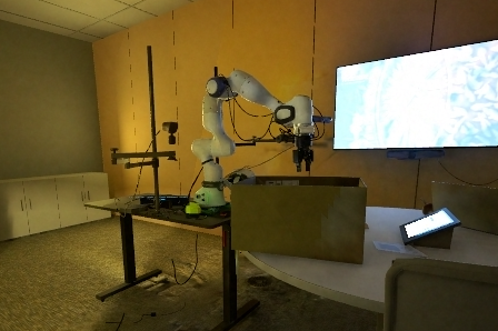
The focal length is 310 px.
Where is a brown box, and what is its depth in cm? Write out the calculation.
Position in the image: (327, 216)
Opposite edges: (231, 218), (365, 220)
Apparent size = √((365 − 231)² + (220 − 218)²) = 134 px
Actual size ≈ 46.1 cm
Depth = focal length × actual size / apparent size = 310 × 46.1 / 134 = 106.6 cm
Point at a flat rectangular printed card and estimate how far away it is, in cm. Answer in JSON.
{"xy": [415, 251], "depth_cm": 116.4}
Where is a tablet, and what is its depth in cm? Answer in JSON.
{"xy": [429, 230], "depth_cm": 121.5}
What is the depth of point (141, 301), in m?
2.322
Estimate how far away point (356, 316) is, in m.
2.061
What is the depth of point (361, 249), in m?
1.046
